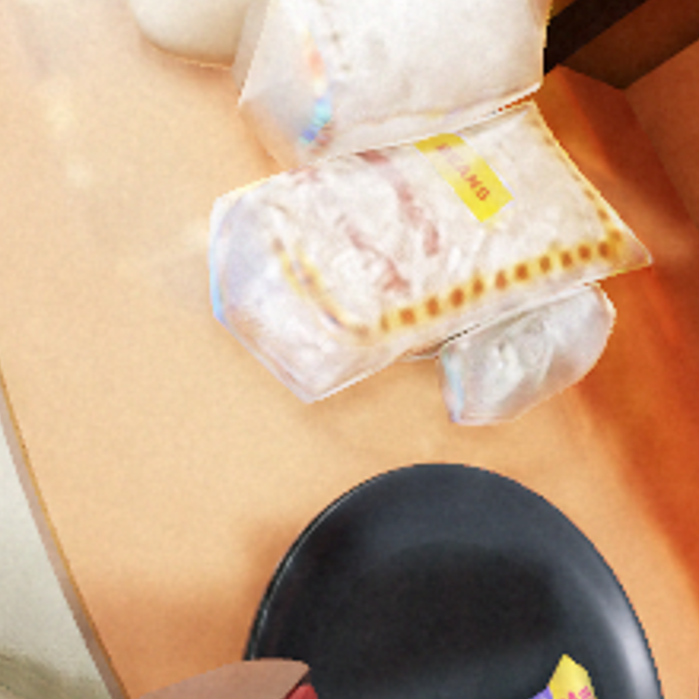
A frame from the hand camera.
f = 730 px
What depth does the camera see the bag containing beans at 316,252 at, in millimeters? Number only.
291
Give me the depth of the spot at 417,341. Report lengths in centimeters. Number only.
29.8
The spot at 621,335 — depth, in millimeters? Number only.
542
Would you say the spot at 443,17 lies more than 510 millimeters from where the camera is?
No
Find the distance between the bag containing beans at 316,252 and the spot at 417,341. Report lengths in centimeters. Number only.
5.5
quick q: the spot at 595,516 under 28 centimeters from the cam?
No
